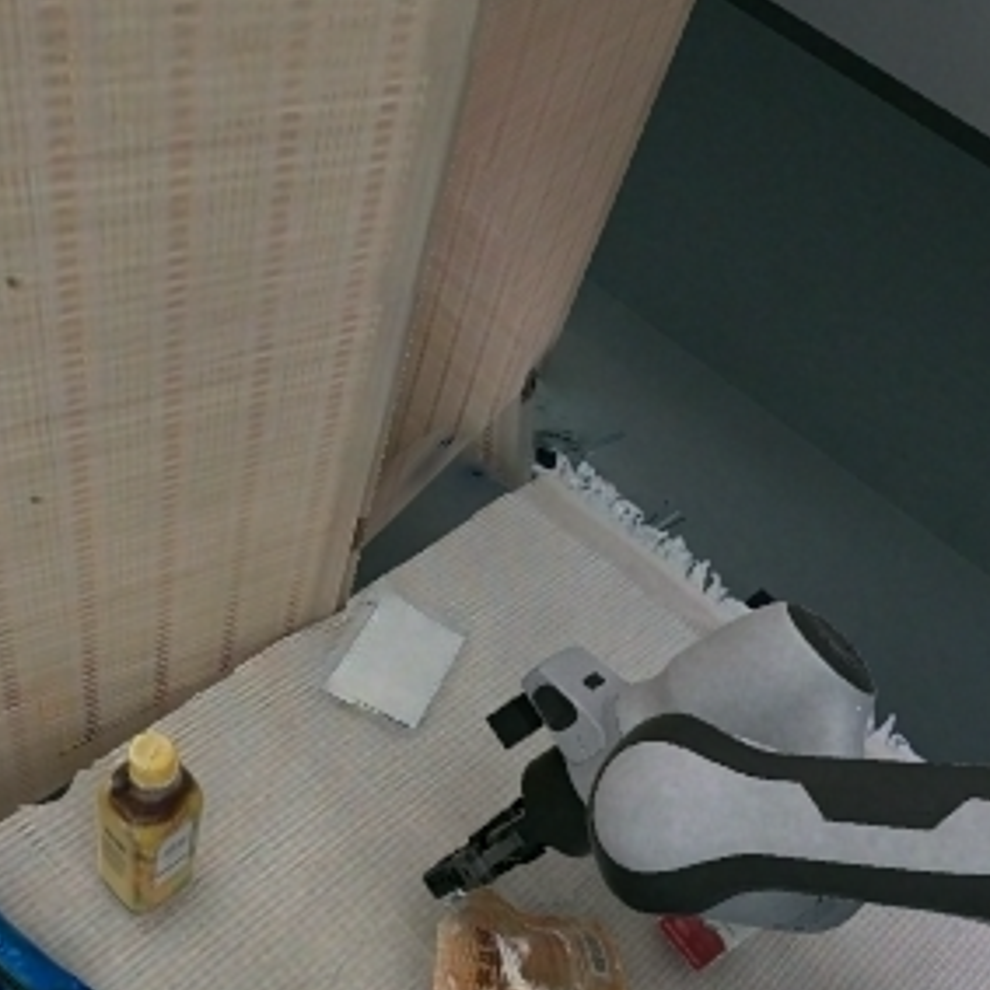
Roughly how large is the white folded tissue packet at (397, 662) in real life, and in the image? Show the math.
Actual size: about 10.7 cm
Endpoints: (347, 628), (437, 689)
Size in pixels = sqrt((437 - 347)^2 + (689 - 628)^2) = 109 px
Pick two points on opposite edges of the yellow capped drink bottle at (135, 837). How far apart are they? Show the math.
Actual size: about 6.8 cm
Endpoints: (98, 837), (198, 837)
Size in pixels = 198 - 98 = 100 px
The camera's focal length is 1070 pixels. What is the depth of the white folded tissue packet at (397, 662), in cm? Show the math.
Distance from the camera = focal length * actual size / size in pixels = 1070 * 10.7 / 109 = 105.0 cm
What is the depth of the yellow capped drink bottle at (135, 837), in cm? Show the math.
Distance from the camera = focal length * actual size / size in pixels = 1070 * 6.8 / 100 = 72.8 cm
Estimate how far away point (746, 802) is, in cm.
48.9
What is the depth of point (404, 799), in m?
0.953
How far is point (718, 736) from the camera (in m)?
0.517
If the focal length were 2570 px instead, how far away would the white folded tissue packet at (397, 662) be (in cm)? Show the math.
Distance from the camera = focal length * actual size / size in pixels = 2570 * 10.7 / 109 = 252.3 cm
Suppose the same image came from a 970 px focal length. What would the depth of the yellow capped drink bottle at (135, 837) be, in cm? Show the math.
Distance from the camera = focal length * actual size / size in pixels = 970 * 6.8 / 100 = 66.0 cm
